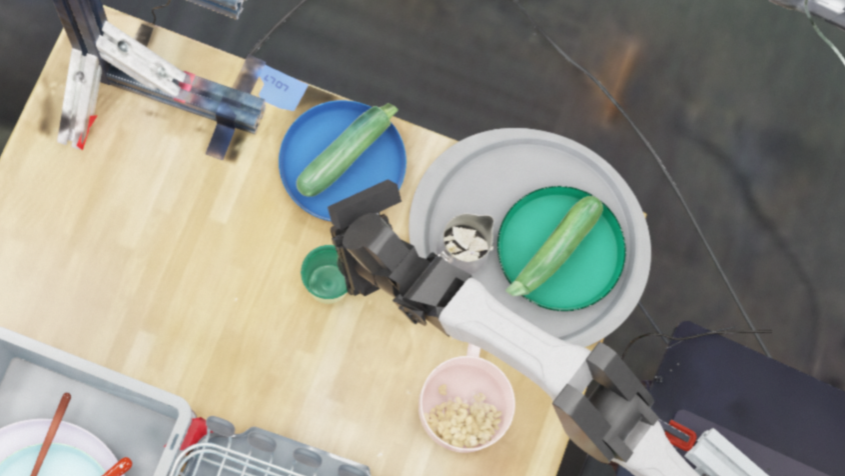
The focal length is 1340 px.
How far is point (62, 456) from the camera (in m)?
1.816
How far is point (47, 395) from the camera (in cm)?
183.9
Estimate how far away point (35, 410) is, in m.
1.833
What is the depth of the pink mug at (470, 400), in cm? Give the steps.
Actual size ≈ 13.1 cm
Opposite edges: (427, 433), (505, 375)
Apparent size = √((505 − 427)² + (433 − 375)²) = 97 px
Depth = focal length × actual size / apparent size = 1340 × 13.1 / 97 = 181.0 cm
